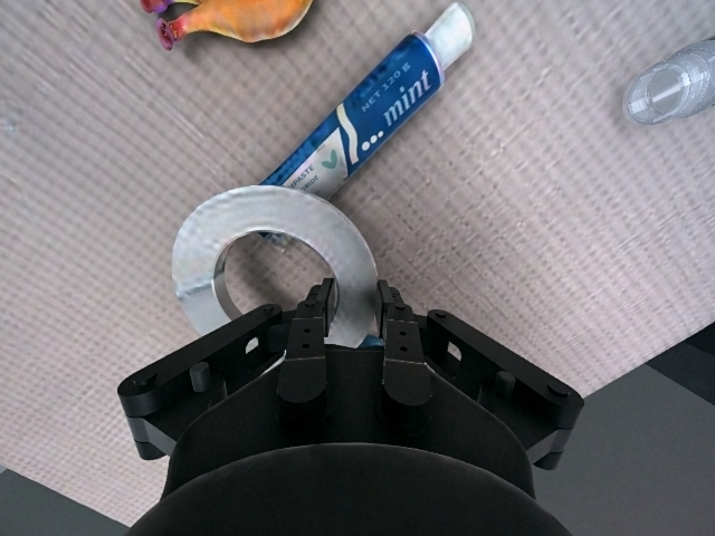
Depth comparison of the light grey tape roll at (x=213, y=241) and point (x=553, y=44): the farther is point (x=553, y=44).
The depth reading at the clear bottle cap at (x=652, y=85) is 14.8 centimetres.
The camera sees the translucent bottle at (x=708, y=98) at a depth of 13.9 centimetres.
